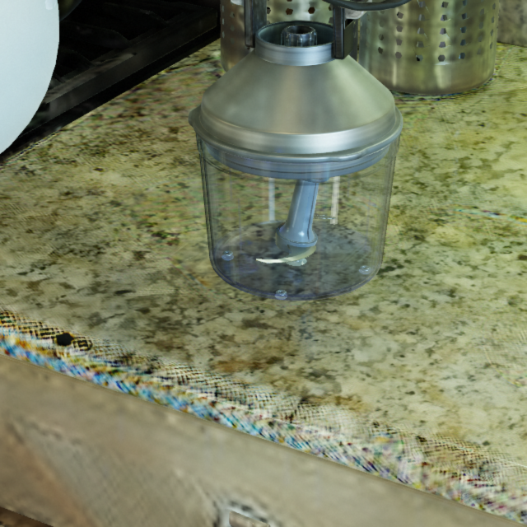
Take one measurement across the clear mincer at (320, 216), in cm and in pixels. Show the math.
Actual size ≈ 11.9 cm
Opposite edges: (205, 217), (388, 216)
Size in the image = √((388 - 205)² + (217 - 216)²) = 183 px
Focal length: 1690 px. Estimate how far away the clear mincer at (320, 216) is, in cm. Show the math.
Depth = focal length × actual size / size in the image = 1690 × 11.9 / 183 = 109.9 cm
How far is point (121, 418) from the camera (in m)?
1.096
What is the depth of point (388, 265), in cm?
115.6
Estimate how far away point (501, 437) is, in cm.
96.7
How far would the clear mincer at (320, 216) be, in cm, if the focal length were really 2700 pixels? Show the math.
Depth = focal length × actual size / size in the image = 2700 × 11.9 / 183 = 175.6 cm
